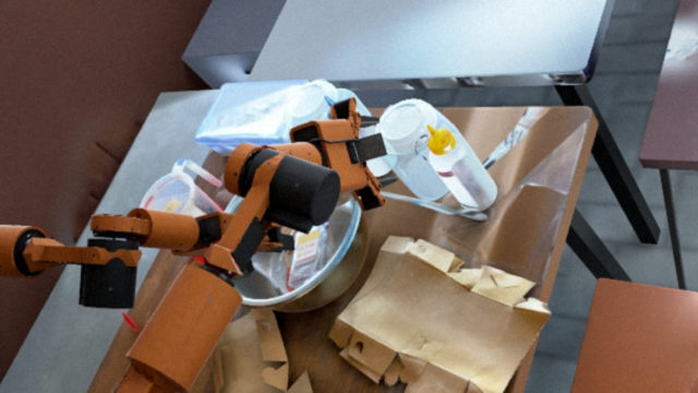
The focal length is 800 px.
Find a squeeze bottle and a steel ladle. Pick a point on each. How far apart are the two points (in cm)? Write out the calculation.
Squeeze bottle: pixel (466, 168), depth ≈ 103.1 cm
Steel ladle: pixel (473, 216), depth ≈ 109.1 cm
Difference across the image ≈ 6.7 cm
Depth difference = 109.1 − 103.1 = 6.0 cm
Straight-line distance = √(difference across the image² + depth difference²) = √(6.7² + 6.0²) = 9.0 cm
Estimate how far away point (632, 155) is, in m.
1.76
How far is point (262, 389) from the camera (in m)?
1.14
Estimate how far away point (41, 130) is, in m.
1.85
